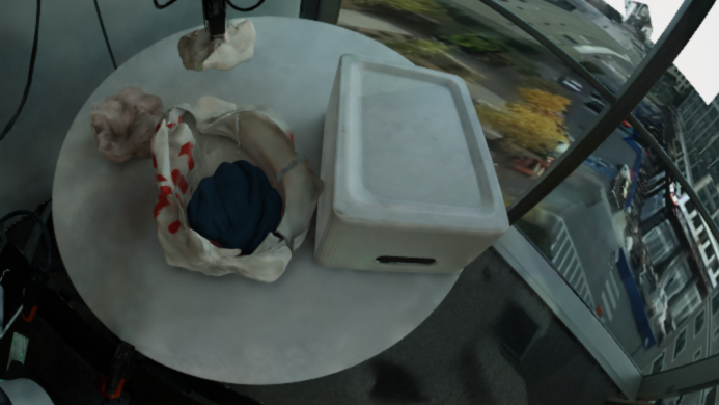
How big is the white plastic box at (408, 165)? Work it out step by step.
Actual span ≈ 28.5 cm
Edge pixels: (321, 159), (495, 172)
Span in pixels = √((495 − 321)² + (172 − 159)²) = 174 px
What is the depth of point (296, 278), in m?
0.487
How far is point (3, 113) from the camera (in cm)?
67.5
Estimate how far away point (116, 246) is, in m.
0.439
